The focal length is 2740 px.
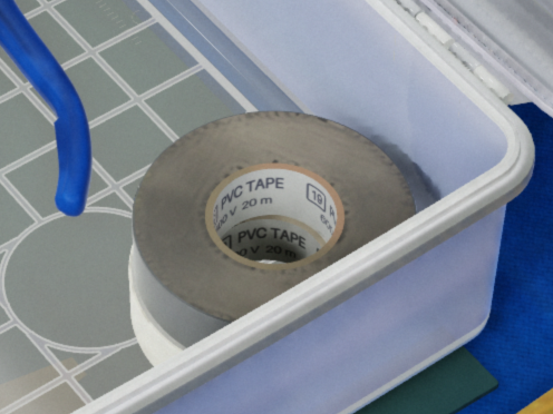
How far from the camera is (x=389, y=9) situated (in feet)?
2.35

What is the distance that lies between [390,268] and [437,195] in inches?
3.11

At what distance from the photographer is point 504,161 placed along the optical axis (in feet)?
2.24

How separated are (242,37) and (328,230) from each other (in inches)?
3.42

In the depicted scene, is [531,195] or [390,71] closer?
[390,71]

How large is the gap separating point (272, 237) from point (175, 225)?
4.2cm

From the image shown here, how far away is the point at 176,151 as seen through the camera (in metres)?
0.73

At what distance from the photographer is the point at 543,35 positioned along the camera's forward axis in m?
0.76

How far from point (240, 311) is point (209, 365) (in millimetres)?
55

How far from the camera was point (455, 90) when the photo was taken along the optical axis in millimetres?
706

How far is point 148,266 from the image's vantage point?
706mm

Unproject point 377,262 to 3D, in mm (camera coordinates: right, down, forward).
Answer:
(24, 13, 663)

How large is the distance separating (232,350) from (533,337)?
12.9cm

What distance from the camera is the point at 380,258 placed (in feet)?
2.18

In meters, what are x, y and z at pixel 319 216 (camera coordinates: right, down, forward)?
(0.011, 0.003, 0.734)

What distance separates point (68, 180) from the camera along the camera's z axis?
0.76 meters

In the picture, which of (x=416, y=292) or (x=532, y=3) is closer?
(x=416, y=292)

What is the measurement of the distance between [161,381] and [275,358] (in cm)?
4.1

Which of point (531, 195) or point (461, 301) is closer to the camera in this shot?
point (461, 301)

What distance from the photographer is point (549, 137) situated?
79.3 centimetres

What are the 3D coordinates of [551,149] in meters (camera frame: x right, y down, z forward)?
(0.079, -0.017, 0.790)
